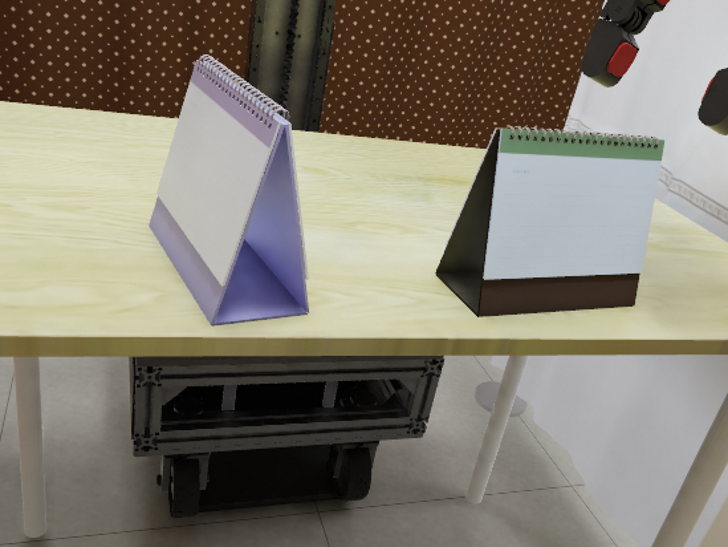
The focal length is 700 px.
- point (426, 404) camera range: 4.1 ft
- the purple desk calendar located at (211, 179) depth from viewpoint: 1.9 ft
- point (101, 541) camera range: 4.1 ft
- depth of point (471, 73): 8.0 ft
